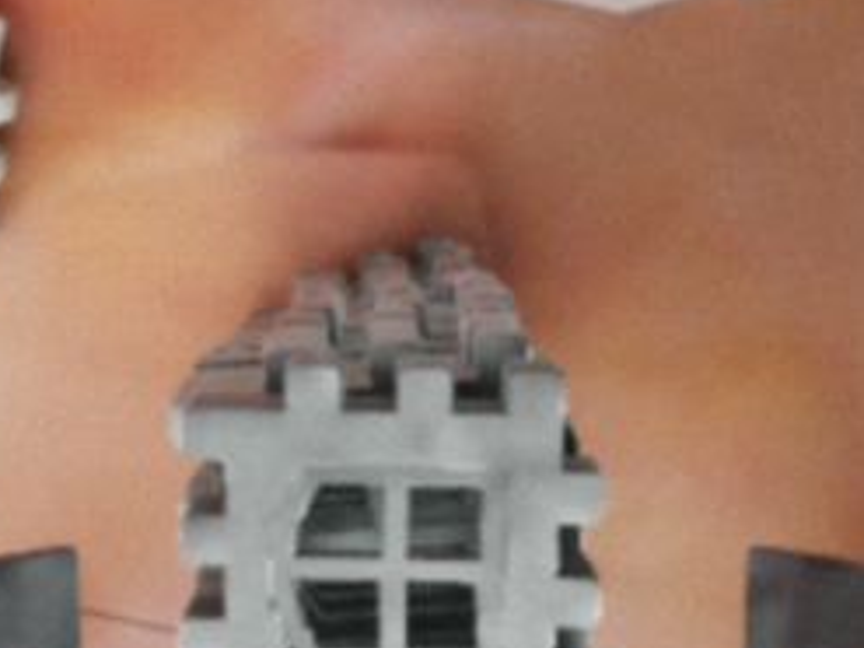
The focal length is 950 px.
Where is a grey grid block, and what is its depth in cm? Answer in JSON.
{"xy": [515, 625], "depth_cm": 12.3}
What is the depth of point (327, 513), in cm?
13.4
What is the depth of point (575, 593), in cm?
12.2
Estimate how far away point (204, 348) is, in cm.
21.4
